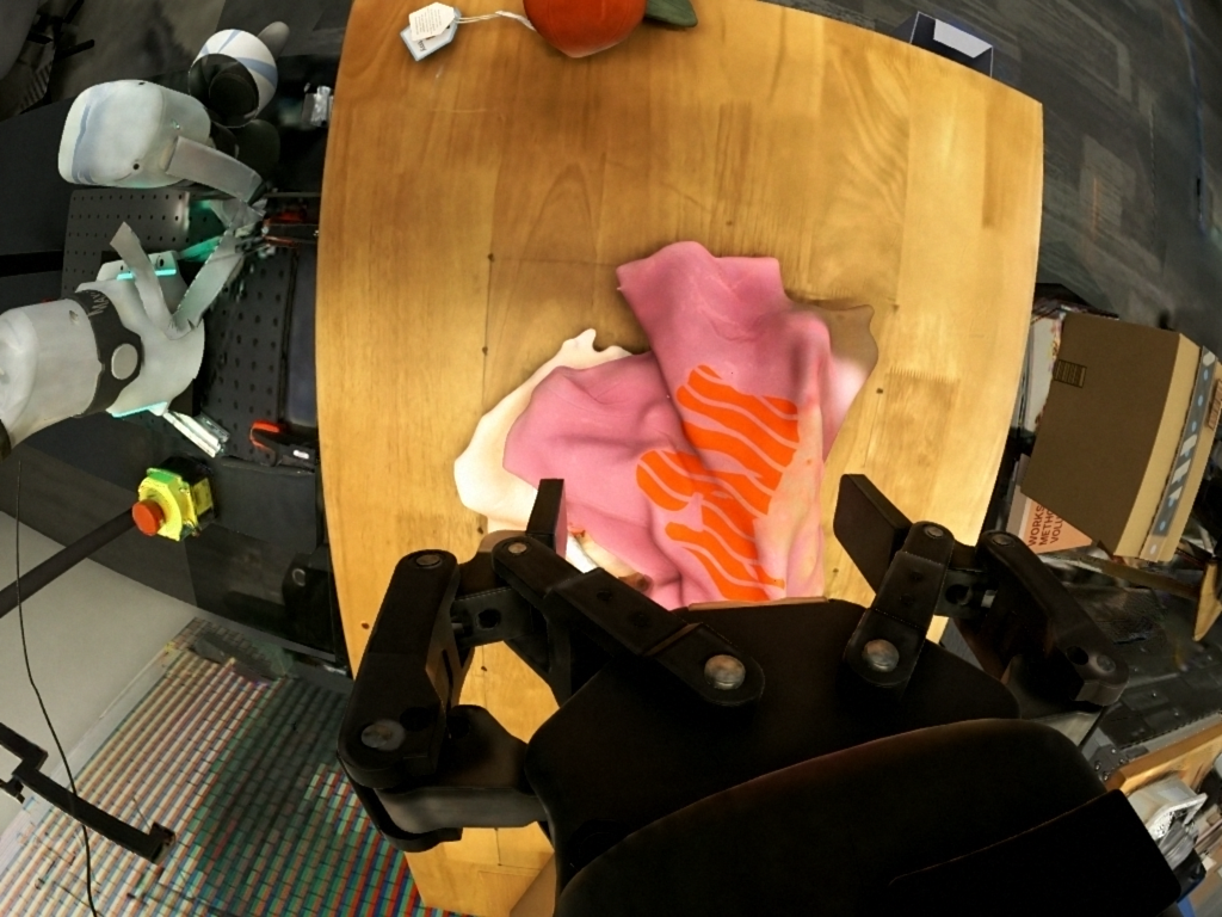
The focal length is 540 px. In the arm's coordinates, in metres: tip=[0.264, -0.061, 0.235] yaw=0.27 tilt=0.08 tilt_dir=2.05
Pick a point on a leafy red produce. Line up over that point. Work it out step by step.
Leafy red produce: at (568, 30)
Spot straight below the gripper: (661, 388)
Error right in the picture ≈ -0.054 m
Error up in the picture ≈ 0.233 m
Picture right, in the arm's axes = (cos(yaw), sin(yaw)) = (cos(0.27), sin(0.27)) = (0.964, 0.267)
Picture up, in the arm's axes = (-sin(yaw), cos(yaw)) = (-0.267, 0.964)
Move = error right × picture right + error up × picture up = -0.054 × (0.964, 0.267) + 0.233 × (-0.267, 0.964) = (-0.114, 0.210) m
Target = tip + move = (0.264, -0.061) + (-0.114, 0.210) = (0.150, 0.149) m
Length of the move = √((-0.114)² + 0.210²) = 0.239 m
Lined up already (within 0.02 m)? 0.239 ≥ 0.02, so no
